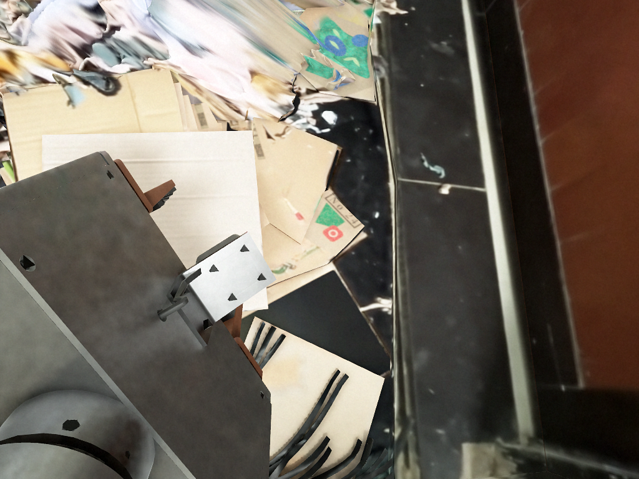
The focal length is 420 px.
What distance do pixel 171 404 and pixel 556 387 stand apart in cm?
61.2

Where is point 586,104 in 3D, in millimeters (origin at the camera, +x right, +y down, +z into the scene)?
(360, -182, 571)

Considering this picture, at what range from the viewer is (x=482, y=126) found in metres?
0.73

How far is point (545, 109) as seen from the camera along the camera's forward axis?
0.64m

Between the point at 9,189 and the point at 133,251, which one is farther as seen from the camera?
the point at 133,251

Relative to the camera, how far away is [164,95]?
0.52 metres

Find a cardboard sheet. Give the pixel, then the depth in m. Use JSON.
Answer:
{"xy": [147, 97], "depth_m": 0.516}

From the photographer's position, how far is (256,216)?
50.9 cm

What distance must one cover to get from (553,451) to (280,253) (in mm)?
471

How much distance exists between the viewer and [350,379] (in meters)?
0.58

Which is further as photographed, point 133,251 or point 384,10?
point 384,10

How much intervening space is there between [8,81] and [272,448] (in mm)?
532

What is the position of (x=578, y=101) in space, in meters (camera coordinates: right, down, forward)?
(0.357, -0.190, 0.584)

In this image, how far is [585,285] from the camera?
0.56 meters

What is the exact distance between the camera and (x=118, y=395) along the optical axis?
118 mm

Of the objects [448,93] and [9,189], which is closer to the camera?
[9,189]

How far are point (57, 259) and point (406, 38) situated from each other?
753 mm

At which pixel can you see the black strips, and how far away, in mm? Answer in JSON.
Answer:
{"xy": [286, 456], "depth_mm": 522}

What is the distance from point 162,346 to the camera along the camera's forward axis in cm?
14.6
